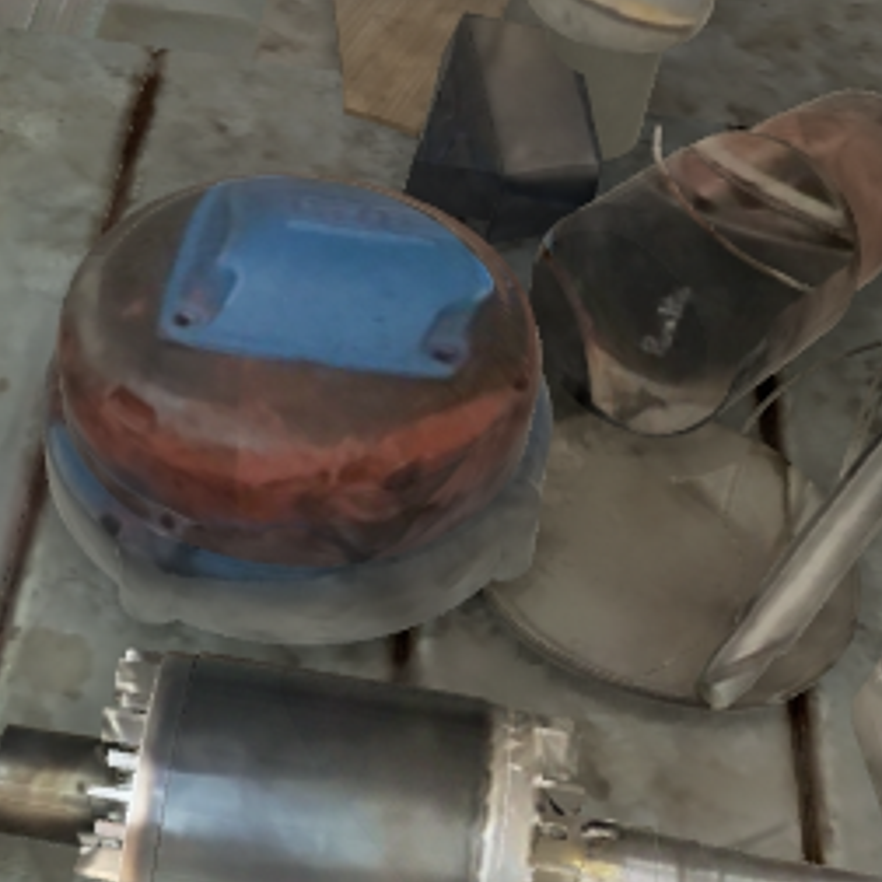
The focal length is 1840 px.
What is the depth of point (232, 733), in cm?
70.0
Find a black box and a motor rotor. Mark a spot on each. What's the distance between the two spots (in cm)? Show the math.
Black box: pixel (495, 85), depth ≈ 110.6 cm
Motor rotor: pixel (288, 852), depth ≈ 68.3 cm
Gap across the image ≈ 36.2 cm
Depth gap = 110.6 - 68.3 = 42.3 cm
Distance = sqrt(gap across the image^2 + depth gap^2) = sqrt(36.2^2 + 42.3^2) = 55.7 cm
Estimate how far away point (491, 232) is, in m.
1.08
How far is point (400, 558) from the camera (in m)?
0.85
